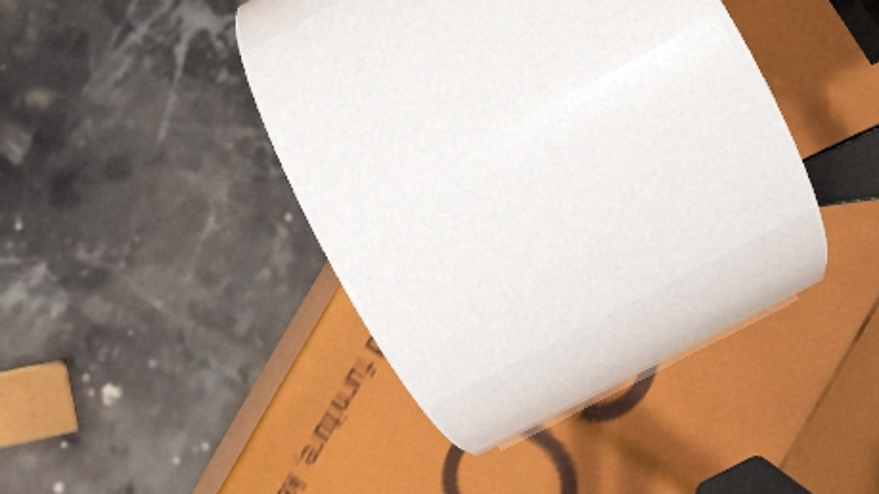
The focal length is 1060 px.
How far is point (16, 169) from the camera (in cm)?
116.2
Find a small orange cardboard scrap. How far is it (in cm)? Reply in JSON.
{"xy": [39, 395], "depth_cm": 114.1}
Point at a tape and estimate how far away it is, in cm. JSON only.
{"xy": [544, 184], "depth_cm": 16.7}
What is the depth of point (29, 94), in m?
1.163
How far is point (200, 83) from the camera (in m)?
1.144
